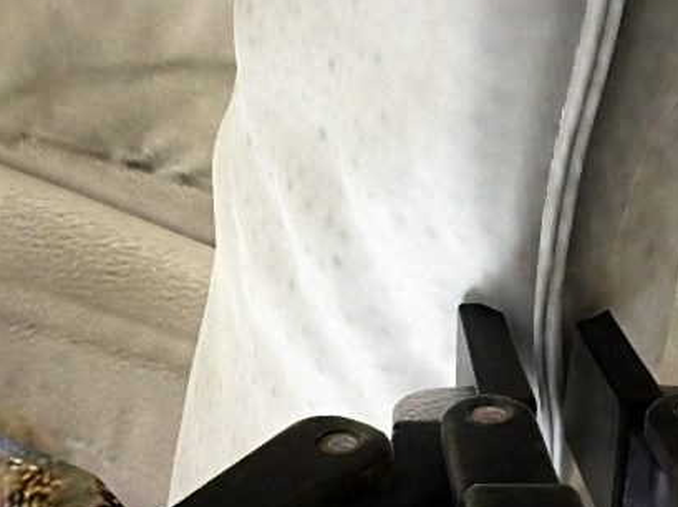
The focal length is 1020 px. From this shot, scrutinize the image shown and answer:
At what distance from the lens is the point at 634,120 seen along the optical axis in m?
0.14

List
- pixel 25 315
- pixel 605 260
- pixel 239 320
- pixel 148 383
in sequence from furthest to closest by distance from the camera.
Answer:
pixel 25 315, pixel 148 383, pixel 239 320, pixel 605 260

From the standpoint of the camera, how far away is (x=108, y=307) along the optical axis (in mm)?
806

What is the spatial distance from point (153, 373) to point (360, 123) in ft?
2.02

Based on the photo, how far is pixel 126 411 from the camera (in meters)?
0.73

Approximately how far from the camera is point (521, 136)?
0.482 ft

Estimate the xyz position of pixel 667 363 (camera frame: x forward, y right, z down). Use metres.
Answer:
(0.743, 0.242, 0.081)

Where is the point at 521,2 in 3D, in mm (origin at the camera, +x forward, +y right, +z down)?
(139, 25, -35)

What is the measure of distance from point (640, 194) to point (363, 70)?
0.05m

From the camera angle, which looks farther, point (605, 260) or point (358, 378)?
point (358, 378)

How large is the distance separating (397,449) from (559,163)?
1.73 inches

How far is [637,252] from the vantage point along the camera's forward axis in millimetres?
165

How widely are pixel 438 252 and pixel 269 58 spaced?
0.06 metres

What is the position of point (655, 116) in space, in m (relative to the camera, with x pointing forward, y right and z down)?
(0.145, 0.046, -0.020)

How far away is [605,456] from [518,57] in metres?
0.06

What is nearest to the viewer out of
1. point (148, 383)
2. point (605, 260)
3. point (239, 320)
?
point (605, 260)

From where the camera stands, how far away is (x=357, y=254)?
0.18 m

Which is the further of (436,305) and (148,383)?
(148,383)

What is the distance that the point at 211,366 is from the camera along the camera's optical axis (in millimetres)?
301

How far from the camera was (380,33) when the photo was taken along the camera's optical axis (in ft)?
0.52

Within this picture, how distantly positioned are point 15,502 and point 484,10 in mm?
487

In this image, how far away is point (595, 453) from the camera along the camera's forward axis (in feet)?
0.48

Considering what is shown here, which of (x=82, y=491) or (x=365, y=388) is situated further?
(x=82, y=491)
